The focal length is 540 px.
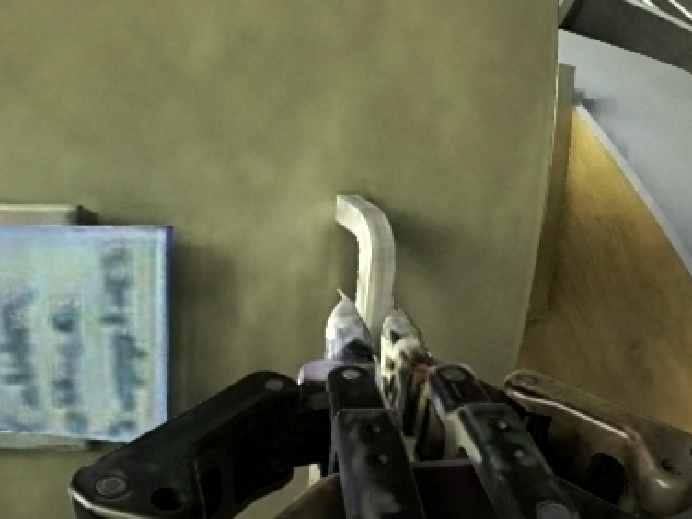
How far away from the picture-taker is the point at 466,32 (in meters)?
0.187

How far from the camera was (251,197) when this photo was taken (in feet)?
0.564

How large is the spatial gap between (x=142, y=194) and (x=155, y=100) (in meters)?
0.029

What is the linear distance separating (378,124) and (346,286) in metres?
0.058

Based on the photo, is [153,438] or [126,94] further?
[126,94]

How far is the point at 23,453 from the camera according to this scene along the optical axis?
0.163 meters

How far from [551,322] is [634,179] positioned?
257 mm

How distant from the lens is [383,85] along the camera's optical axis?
0.180 metres

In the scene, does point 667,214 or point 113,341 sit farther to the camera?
point 667,214

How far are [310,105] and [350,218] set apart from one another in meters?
0.039

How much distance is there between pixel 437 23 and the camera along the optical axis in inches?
7.16

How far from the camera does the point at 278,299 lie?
0.185 m

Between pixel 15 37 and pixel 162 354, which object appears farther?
pixel 162 354

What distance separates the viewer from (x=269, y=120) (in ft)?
0.550

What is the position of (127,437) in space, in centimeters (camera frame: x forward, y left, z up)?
(17.1, 7.3, -6.3)

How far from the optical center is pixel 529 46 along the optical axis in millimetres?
200

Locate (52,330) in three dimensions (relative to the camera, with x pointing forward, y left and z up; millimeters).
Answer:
(153, 91, -24)

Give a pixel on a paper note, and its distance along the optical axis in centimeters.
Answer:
(17, 335), 14.9 centimeters
